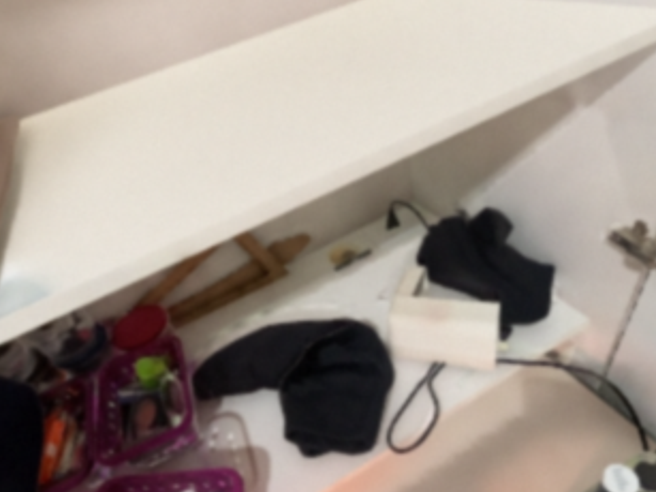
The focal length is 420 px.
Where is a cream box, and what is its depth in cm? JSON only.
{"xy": [464, 341], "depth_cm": 59.0}
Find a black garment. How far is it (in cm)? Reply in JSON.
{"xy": [349, 379], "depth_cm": 59.1}
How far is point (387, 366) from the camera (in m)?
0.624
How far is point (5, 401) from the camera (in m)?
0.570
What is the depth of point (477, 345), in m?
0.584
